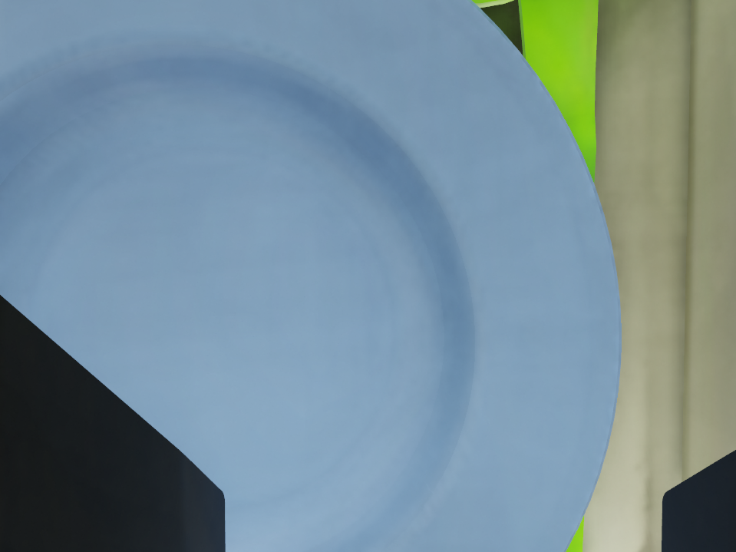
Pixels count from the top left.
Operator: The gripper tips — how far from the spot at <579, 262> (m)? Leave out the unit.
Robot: 0.085
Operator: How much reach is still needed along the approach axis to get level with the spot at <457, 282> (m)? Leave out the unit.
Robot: 0.069
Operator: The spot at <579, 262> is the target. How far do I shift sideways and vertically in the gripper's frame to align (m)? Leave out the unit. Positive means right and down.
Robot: [0.046, -0.043]
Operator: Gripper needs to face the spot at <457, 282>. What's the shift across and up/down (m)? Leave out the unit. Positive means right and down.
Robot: [0.012, -0.036]
